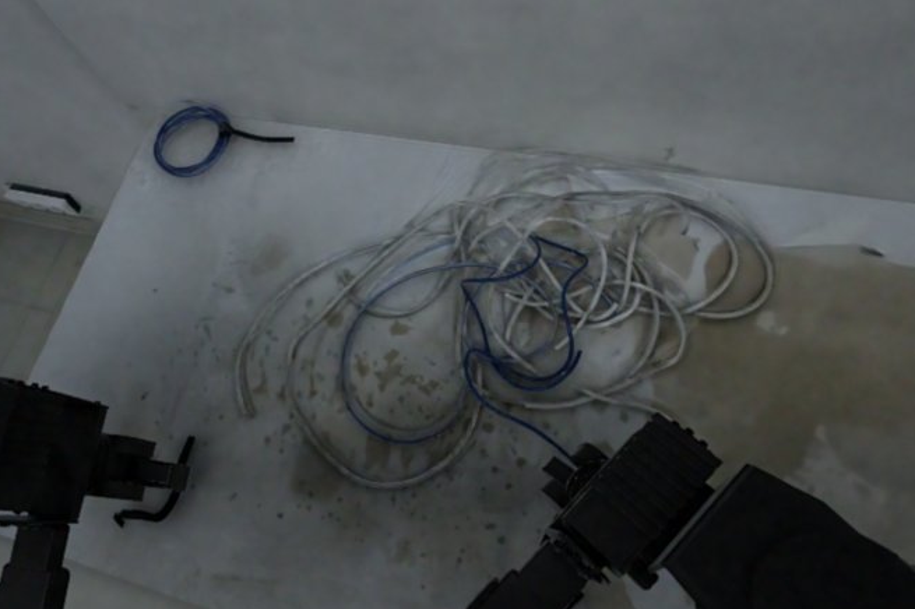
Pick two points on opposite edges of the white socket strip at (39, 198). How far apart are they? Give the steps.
Actual size ≈ 21.3 cm
Endpoints: (7, 192), (87, 207)
Apparent size = √((87 − 7)² + (207 − 192)²) = 81 px
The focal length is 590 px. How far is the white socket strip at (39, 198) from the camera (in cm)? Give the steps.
Depth = focal length × actual size ÷ apparent size = 590 × 21.3 ÷ 81 = 155.1 cm
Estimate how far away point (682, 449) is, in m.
0.335
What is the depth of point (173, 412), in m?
0.711
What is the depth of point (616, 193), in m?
0.700
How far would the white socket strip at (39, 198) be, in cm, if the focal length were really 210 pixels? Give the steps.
Depth = focal length × actual size ÷ apparent size = 210 × 21.3 ÷ 81 = 55.2 cm
